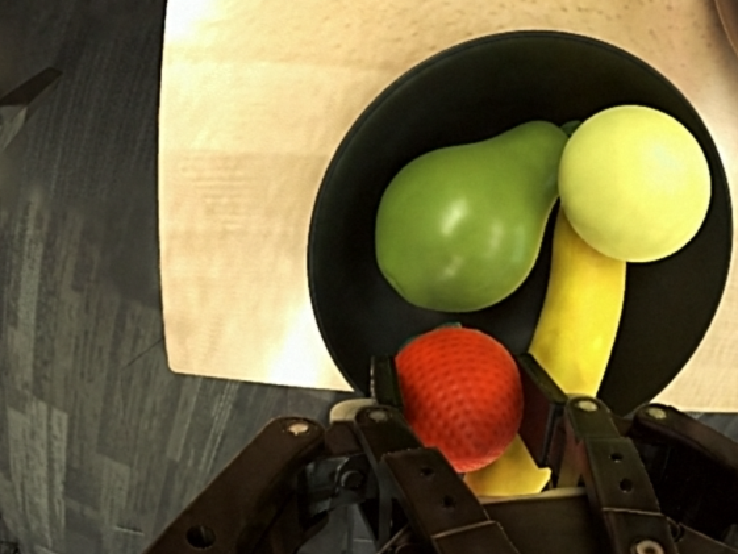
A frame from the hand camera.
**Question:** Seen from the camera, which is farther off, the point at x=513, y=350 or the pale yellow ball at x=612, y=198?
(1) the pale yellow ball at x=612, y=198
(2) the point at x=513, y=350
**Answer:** 2

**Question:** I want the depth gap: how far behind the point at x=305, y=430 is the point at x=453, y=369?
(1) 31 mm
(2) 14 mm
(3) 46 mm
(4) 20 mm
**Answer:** 1

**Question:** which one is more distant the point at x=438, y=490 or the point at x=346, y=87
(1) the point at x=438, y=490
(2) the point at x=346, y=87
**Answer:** 2

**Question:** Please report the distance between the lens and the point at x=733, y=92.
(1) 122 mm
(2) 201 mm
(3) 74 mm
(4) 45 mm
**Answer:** 2

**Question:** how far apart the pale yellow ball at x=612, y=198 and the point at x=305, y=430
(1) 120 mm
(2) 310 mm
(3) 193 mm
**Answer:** 1

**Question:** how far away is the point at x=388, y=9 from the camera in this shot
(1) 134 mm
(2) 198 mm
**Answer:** 2

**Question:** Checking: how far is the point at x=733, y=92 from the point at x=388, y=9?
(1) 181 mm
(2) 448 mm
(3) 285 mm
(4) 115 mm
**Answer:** 1

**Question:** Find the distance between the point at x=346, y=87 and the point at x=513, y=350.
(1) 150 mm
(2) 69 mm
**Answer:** 1

